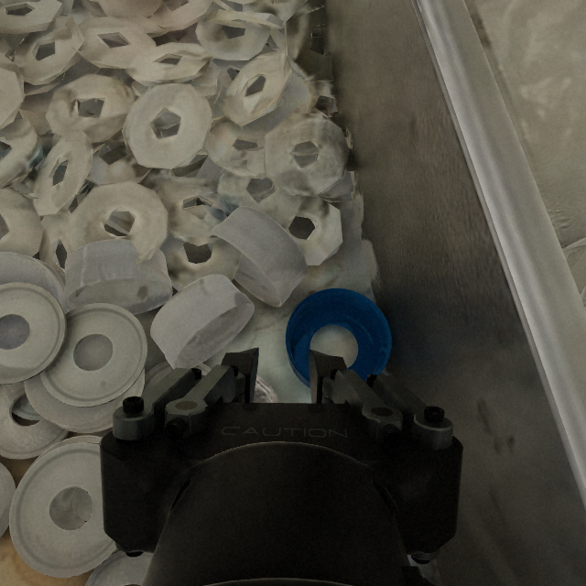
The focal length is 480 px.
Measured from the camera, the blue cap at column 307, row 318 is 29.8cm away.
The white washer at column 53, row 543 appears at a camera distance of 22.2cm.
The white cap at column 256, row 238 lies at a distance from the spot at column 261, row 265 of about 1.5cm.
